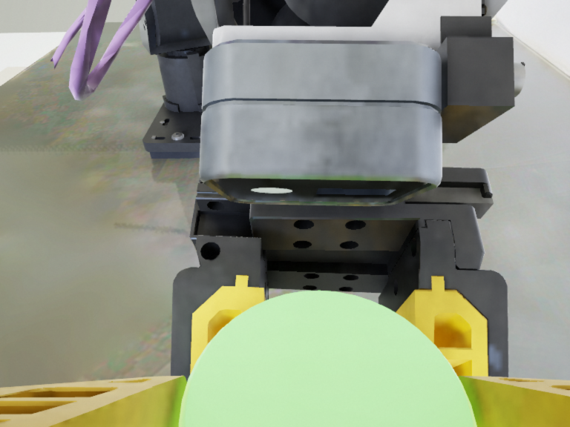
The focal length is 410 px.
Prompt: For this image, determine the depth of point x=209, y=127.
Response: roughly 67 millimeters

Prompt: Please compute the straight-line distance between point x=248, y=322 and point x=313, y=47.
Response: roughly 49 millimeters

Prompt: camera distance: point x=388, y=301 less than point x=228, y=76?
Response: no

Prompt: Point x=313, y=47 — depth?
Response: roughly 66 millimeters

Prompt: Guess how far point x=510, y=90 is from the lens.
Response: roughly 68 millimeters

Prompt: What distance is point x=248, y=322 from the camera at?
Response: roughly 75 millimeters

Prompt: Depth of point x=339, y=185 from the viewer?
Response: roughly 76 millimeters

